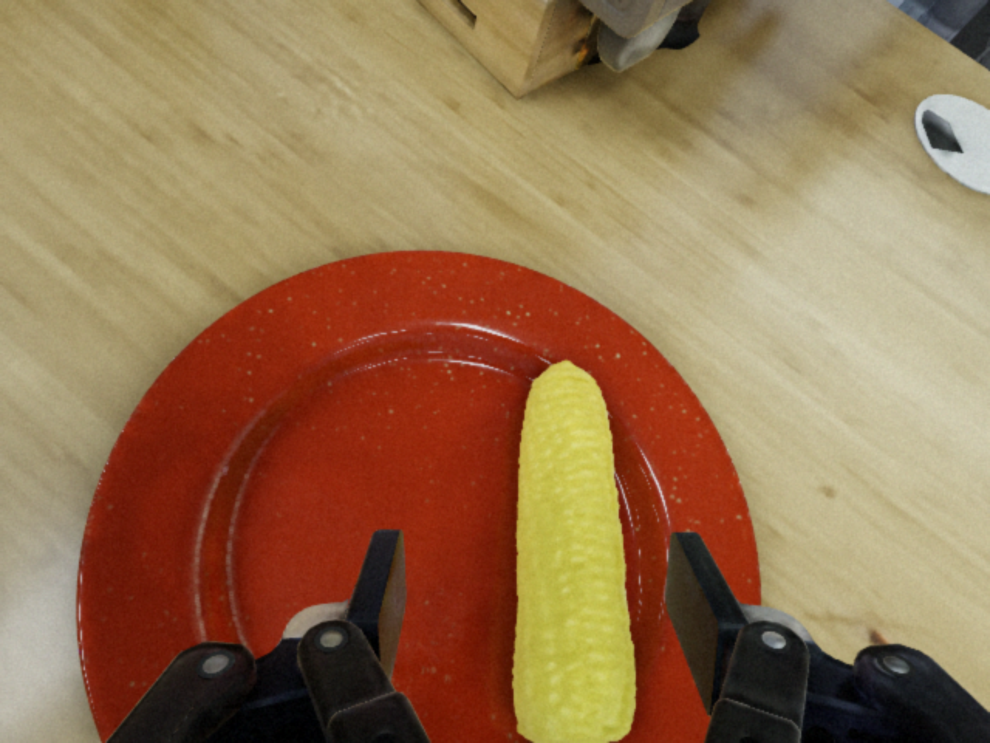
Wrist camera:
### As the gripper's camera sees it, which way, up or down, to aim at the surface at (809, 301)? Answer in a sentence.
In the camera picture, the jaws need to travel toward the surface at (809, 301) by going up.

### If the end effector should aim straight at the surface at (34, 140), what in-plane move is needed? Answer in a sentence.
The alignment correction needed for the surface at (34, 140) in the gripper frame is 0.226m left and 0.108m up.

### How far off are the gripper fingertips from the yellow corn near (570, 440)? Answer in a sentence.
The straight-line distance between the gripper tips and the yellow corn near (570, 440) is 0.095m.

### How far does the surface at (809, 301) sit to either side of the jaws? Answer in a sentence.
The lateral shift required before the jaws line up with the surface at (809, 301) is 0.168m right.

